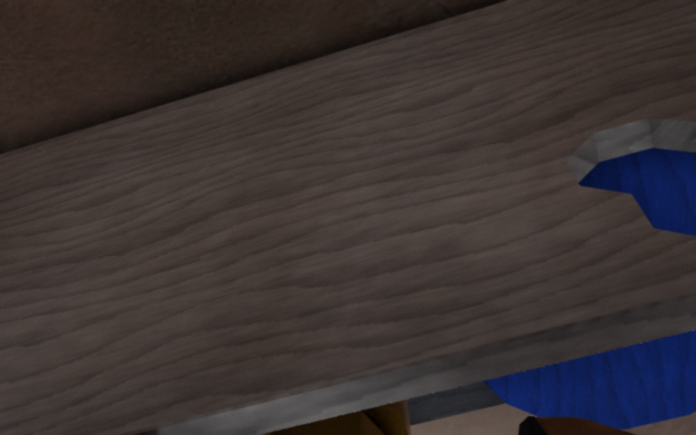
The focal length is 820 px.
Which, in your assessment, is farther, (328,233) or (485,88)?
(485,88)

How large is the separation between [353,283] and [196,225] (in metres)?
0.039

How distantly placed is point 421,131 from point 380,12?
0.194ft

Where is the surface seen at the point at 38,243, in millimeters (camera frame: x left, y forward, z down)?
(55, 147, 5)

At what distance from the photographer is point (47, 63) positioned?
19.3 centimetres

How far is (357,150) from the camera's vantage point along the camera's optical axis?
0.459 feet

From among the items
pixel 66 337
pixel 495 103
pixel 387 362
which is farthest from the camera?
pixel 495 103

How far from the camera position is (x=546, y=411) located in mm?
159

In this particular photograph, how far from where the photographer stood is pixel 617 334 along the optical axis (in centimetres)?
8.8

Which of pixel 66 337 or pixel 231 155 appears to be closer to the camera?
pixel 66 337

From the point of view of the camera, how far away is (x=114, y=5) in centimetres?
18.7

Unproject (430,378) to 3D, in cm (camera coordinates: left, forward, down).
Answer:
(-0.9, 9.1, 1.8)

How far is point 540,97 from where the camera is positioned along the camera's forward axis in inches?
5.35

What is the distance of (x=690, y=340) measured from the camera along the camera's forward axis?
15.1 cm

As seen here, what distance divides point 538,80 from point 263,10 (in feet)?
0.240

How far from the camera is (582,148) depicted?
119mm

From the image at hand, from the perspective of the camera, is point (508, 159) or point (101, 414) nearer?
point (101, 414)

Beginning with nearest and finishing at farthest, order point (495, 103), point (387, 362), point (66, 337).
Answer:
point (387, 362) < point (66, 337) < point (495, 103)

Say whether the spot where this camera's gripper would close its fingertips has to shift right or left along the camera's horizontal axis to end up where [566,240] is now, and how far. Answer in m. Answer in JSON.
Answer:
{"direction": "right", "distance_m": 0.028}

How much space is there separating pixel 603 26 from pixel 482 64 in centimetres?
2.3

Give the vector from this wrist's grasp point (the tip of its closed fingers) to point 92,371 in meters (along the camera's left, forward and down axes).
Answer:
(0.032, 0.010, -0.009)

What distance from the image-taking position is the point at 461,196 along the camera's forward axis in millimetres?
117

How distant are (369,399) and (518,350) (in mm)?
17

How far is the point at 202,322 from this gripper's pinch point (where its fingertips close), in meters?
0.026

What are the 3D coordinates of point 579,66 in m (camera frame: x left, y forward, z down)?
(-0.040, 0.141, -0.026)

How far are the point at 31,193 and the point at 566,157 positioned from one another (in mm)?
110
